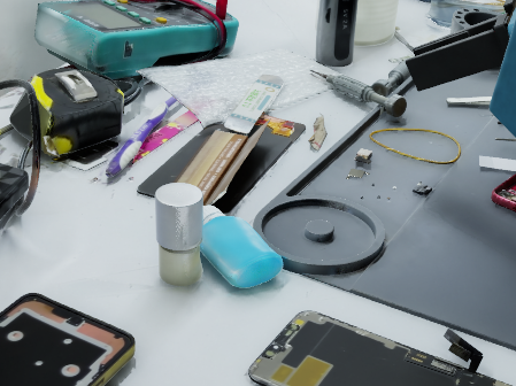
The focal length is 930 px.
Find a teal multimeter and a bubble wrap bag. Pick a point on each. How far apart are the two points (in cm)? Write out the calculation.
Teal multimeter: pixel (154, 39), depth ≈ 79.0 cm
Bubble wrap bag: pixel (222, 97), depth ≈ 76.5 cm
Gap in the image plane ≈ 7.6 cm
Depth gap = 79.0 - 76.5 = 2.5 cm
Total distance = √(gap in the image plane² + depth gap²) = √(7.6² + 2.5²) = 8.0 cm
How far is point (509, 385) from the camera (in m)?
0.481
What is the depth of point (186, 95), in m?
0.748
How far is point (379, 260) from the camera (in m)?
0.580
